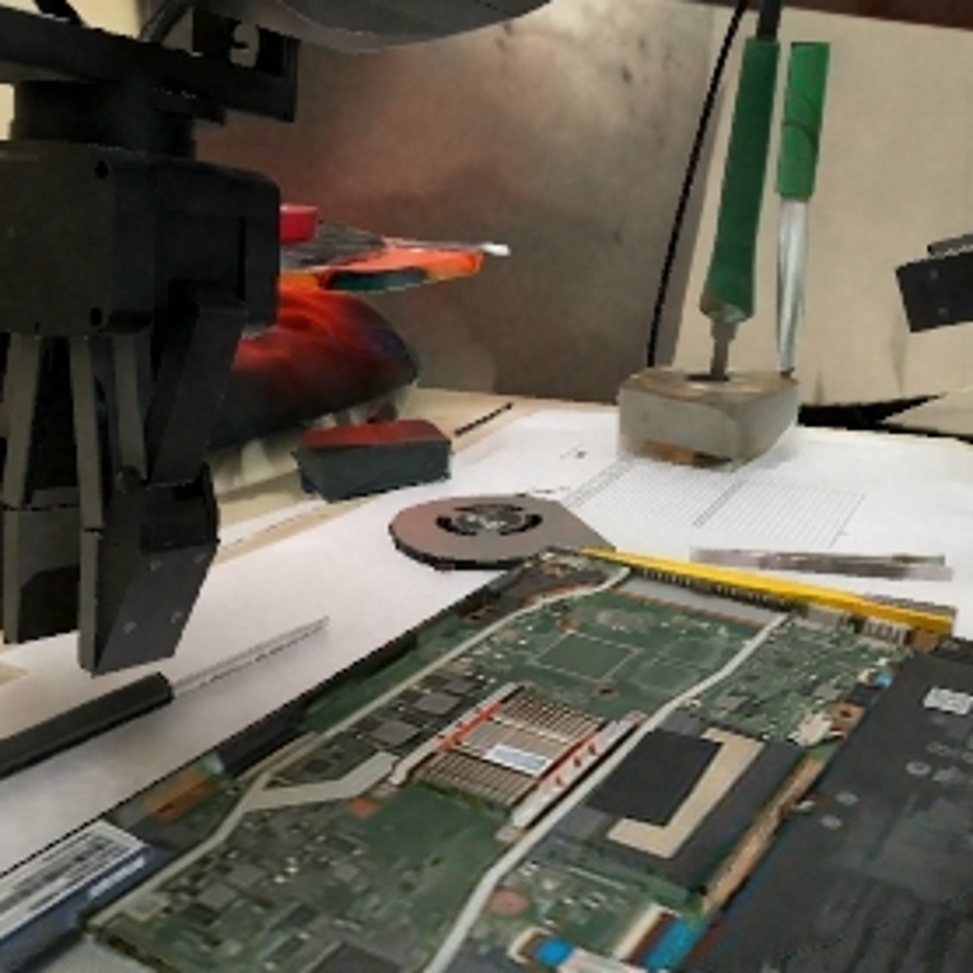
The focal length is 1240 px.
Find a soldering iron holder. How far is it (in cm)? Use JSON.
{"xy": [698, 404], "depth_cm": 60.6}
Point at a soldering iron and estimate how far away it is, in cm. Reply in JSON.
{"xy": [726, 267], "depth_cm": 59.6}
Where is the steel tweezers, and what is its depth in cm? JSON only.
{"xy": [918, 561], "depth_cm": 48.1}
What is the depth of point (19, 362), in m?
0.331
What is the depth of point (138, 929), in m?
0.241
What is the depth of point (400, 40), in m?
0.316
